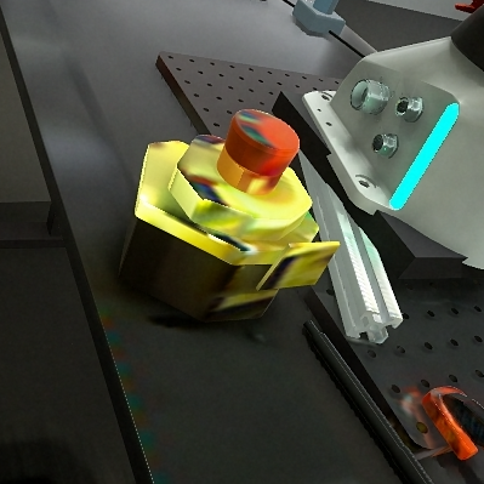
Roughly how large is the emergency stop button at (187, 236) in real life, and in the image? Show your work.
Actual span ≈ 11.7 cm
Endpoints: (120, 263), (305, 191)
Apparent span = sqrt((305 - 120)^2 + (263 - 191)^2) = 199 px
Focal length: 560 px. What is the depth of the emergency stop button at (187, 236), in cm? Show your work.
Depth = focal length * actual span / apparent span = 560 * 11.7 / 199 = 32.9 cm
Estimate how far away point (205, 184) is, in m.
0.301
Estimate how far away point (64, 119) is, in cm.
46.1
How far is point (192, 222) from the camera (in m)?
0.300
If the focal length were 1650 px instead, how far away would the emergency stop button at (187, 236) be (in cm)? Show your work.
Depth = focal length * actual span / apparent span = 1650 * 11.7 / 199 = 97.0 cm
